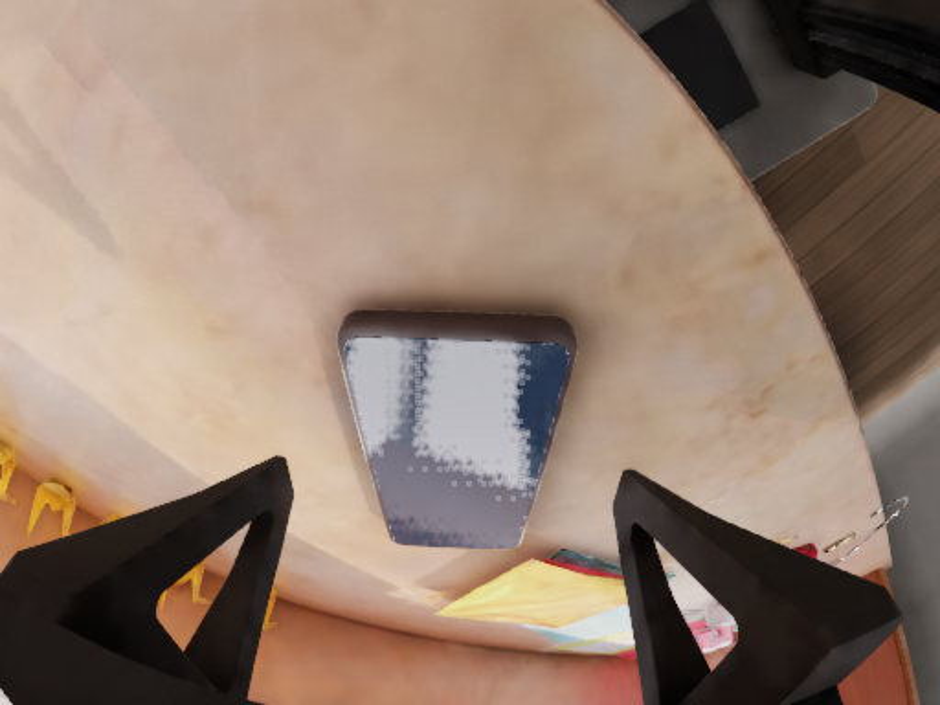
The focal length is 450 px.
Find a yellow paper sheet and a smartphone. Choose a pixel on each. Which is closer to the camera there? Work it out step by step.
Yellow paper sheet: at (557, 601), depth ≈ 32.3 cm
Smartphone: at (474, 399), depth ≈ 15.4 cm
Depths: 15.4 < 32.3
Closer: smartphone
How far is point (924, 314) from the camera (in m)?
1.02
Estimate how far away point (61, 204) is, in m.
0.11
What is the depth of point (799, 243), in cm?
91.1
